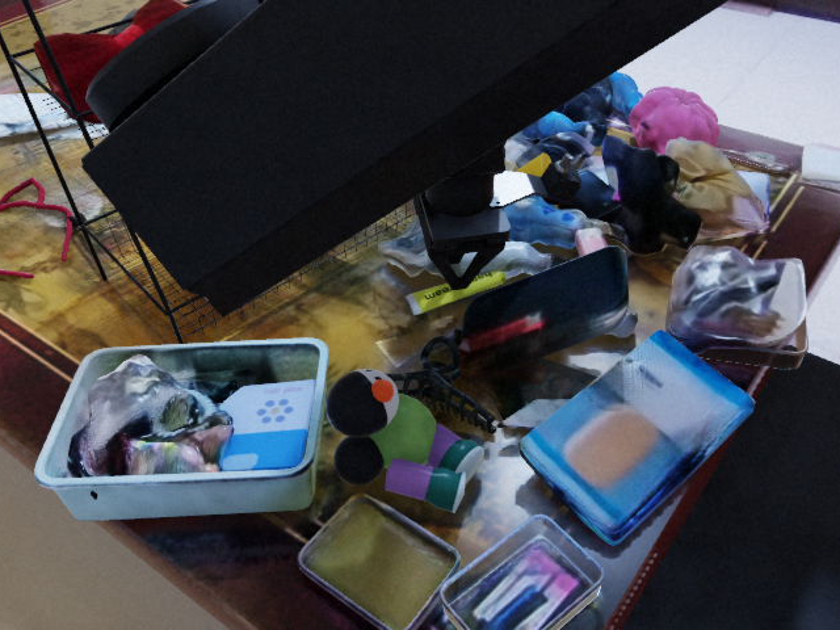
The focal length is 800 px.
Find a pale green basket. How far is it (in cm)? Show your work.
Location: (181, 490)
Opposite edges: (47, 436), (322, 423)
Span in the image = sqrt((322 - 47)^2 + (436 - 423)^2) = 275 px
Real span ≈ 20.1 cm
Distance = focal length * real span / span in the image = 800 * 20.1 / 275 = 58.5 cm
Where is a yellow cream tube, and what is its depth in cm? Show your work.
Location: (419, 301)
Opposite edges: (409, 305), (515, 270)
Span in the image = sqrt((515 - 409)^2 + (305 - 270)^2) = 112 px
Real span ≈ 10.8 cm
Distance = focal length * real span / span in the image = 800 * 10.8 / 112 = 77.1 cm
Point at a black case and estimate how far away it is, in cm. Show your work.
Location: (515, 361)
Opposite edges: (460, 371), (627, 307)
Span in the image = sqrt((627 - 460)^2 + (371 - 307)^2) = 179 px
Real span ≈ 14.8 cm
Distance = focal length * real span / span in the image = 800 * 14.8 / 179 = 66.1 cm
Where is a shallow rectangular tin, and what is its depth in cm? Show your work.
Location: (369, 550)
Opposite edges: (347, 606), (410, 519)
Span in the image = sqrt((410 - 347)^2 + (606 - 519)^2) = 107 px
Real span ≈ 7.2 cm
Distance = focal length * real span / span in the image = 800 * 7.2 / 107 = 53.8 cm
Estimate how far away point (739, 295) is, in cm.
70.6
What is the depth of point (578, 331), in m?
0.628
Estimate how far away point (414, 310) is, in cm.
74.7
